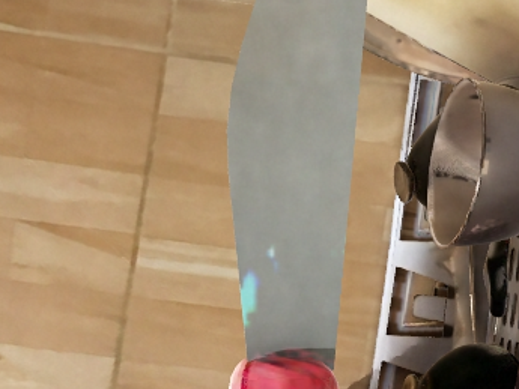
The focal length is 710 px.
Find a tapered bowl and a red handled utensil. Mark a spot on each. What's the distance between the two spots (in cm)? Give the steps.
Tapered bowl: pixel (513, 188), depth ≈ 43.2 cm
Red handled utensil: pixel (291, 382), depth ≈ 9.4 cm
Gap in the image plane ≈ 16.2 cm
Depth gap = 43.2 - 9.4 = 33.8 cm
Distance = sqrt(gap in the image plane^2 + depth gap^2) = sqrt(16.2^2 + 33.8^2) = 37.5 cm
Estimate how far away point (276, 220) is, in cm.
9.5
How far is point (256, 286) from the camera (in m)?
0.097
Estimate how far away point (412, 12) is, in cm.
57.2
